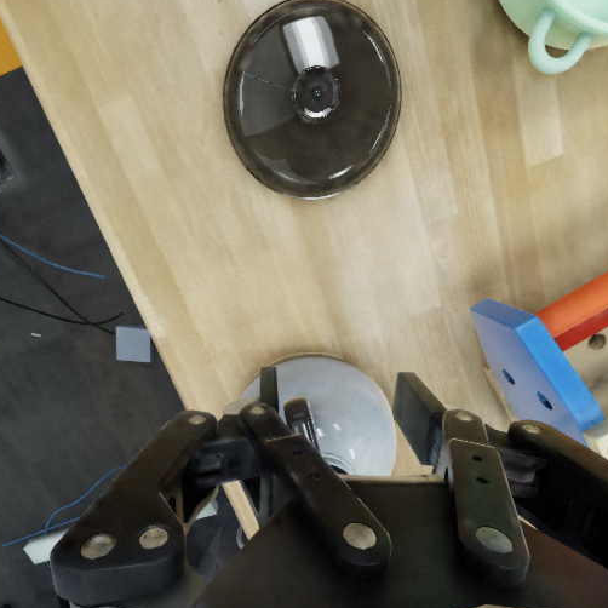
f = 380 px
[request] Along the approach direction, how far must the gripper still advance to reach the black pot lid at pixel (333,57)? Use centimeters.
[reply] 13.7
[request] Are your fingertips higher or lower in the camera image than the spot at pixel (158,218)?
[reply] lower
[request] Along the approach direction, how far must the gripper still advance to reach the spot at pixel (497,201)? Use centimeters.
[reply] 15.2
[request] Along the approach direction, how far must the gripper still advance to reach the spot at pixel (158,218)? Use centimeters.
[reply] 15.3
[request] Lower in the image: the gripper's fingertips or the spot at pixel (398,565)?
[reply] the spot at pixel (398,565)
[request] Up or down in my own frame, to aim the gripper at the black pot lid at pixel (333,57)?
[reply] up
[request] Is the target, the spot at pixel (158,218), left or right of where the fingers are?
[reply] left
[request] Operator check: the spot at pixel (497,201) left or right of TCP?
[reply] right
